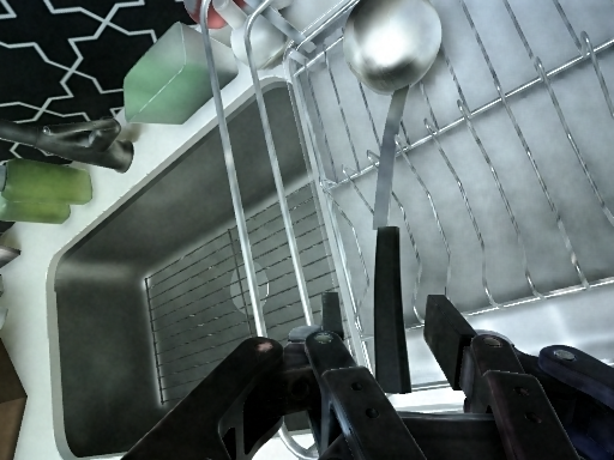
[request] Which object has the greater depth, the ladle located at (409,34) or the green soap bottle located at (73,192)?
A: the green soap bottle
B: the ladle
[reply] A: the green soap bottle
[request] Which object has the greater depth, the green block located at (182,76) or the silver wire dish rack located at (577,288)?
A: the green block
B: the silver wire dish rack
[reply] A: the green block
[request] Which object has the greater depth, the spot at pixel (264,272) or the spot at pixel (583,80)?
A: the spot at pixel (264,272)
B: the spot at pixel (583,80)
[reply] A: the spot at pixel (264,272)
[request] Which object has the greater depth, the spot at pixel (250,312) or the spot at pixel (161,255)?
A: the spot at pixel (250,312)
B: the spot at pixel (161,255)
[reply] B: the spot at pixel (161,255)
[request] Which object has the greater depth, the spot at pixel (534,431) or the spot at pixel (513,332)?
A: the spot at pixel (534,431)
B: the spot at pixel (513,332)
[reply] B: the spot at pixel (513,332)
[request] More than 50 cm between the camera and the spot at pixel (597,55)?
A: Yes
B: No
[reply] B: No
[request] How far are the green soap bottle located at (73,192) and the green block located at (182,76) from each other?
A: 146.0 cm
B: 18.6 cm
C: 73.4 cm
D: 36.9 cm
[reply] D: 36.9 cm
